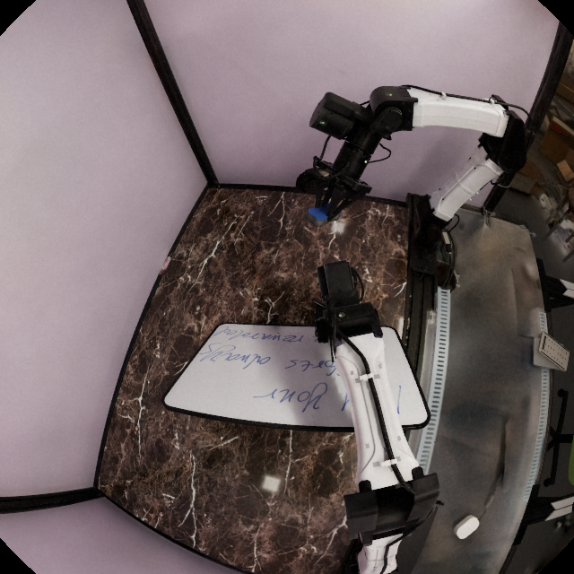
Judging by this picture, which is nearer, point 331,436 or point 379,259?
point 331,436

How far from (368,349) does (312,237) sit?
498 mm

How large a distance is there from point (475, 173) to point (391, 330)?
0.386 metres

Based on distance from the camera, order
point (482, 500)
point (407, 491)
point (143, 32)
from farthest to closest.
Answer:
1. point (143, 32)
2. point (482, 500)
3. point (407, 491)

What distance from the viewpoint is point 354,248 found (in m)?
0.705

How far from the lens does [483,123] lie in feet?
0.956

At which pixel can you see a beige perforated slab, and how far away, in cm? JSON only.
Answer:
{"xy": [554, 353], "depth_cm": 45.1}

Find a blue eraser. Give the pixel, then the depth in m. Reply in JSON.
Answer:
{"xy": [320, 216], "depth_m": 0.486}

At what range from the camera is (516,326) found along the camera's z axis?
0.530 meters

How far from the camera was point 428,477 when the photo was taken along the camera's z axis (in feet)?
0.570

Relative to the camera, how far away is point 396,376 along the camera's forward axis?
1.326 ft

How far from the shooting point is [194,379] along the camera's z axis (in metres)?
0.422

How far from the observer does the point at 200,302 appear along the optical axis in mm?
698

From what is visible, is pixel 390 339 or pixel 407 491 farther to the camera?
pixel 390 339

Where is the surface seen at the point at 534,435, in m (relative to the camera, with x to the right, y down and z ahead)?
(0.655, 0.394, 0.392)

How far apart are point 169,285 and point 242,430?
464 millimetres

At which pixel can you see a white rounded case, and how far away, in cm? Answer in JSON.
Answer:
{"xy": [468, 520], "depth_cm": 32.9}

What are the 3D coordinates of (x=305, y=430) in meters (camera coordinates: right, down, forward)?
(0.025, 0.194, 0.319)

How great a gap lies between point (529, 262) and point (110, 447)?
1.412 meters

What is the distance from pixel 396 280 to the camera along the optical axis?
2.126 ft
